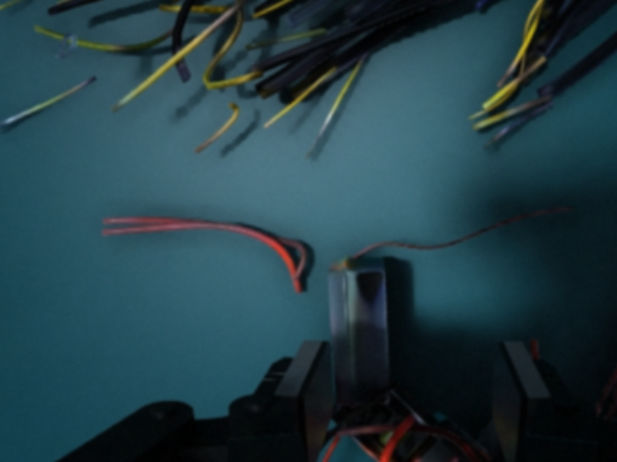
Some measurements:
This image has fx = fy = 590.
From this vantage point, how far off is the grey module at (353, 340)?
18.4 cm.
What's the camera's distance to the point at (33, 340)?
24.5 cm.
So how far away from us is the point at (234, 404) in this picture?
11.4 cm.
